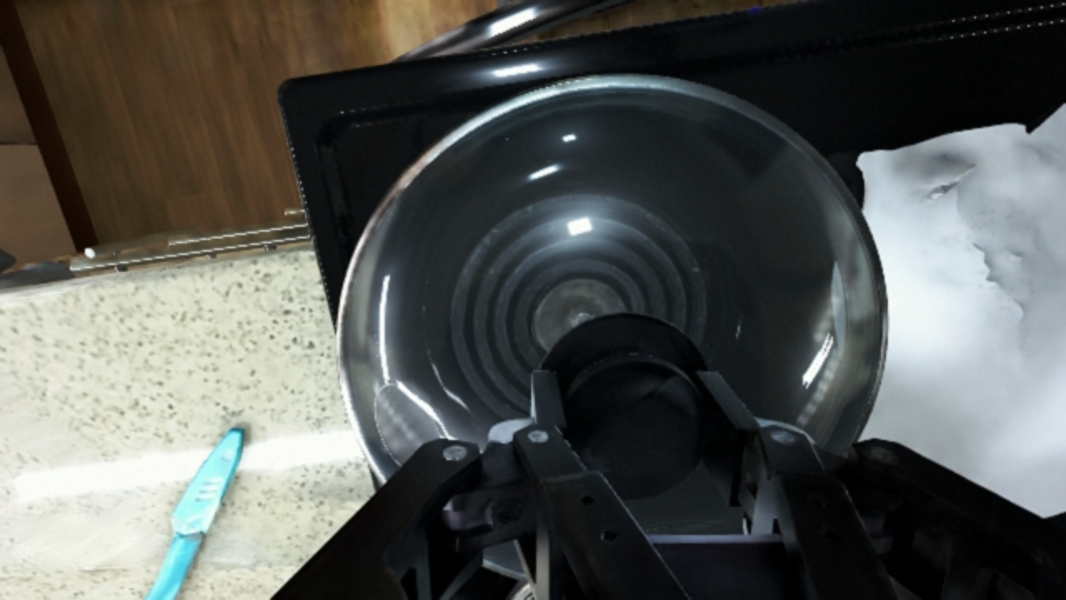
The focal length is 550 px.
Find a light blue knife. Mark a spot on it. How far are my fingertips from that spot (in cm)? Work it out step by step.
Where the fingertips would meet: at (622, 400), depth ≈ 17.0 cm
Light blue knife: at (179, 555), depth ≈ 40.7 cm
Ahead = object depth - fingertip depth = 40.7 - 17.0 = 23.7 cm
Right of the fingertips ≈ -29.2 cm
Down from the fingertips ≈ 16.0 cm
Straight-line distance = sqrt(ahead^2 + right^2 + down^2) = sqrt(23.7^2 + (-29.2)^2 + 16.0^2) = 40.9 cm
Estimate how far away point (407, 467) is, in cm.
10.9
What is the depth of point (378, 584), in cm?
8.0
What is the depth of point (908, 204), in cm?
30.6
